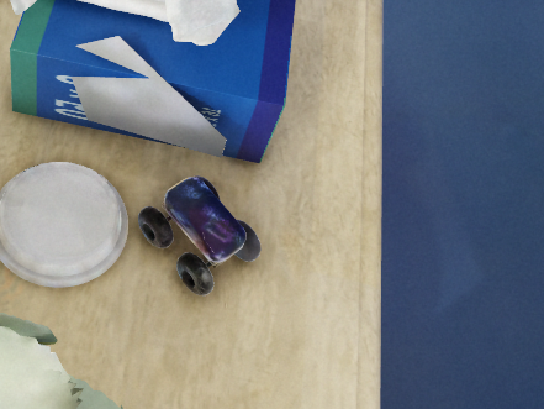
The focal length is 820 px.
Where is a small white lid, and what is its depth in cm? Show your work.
Position in the image: (49, 246)
Opposite edges: (58, 162), (58, 287)
Size in the image = 287 − 162 = 125 px
True size ≈ 8.7 cm
Depth = focal length × true size / size in the image = 820 × 8.7 / 125 = 57.1 cm
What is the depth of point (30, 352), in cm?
31.1
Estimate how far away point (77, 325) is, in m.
0.515
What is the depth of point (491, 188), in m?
1.718
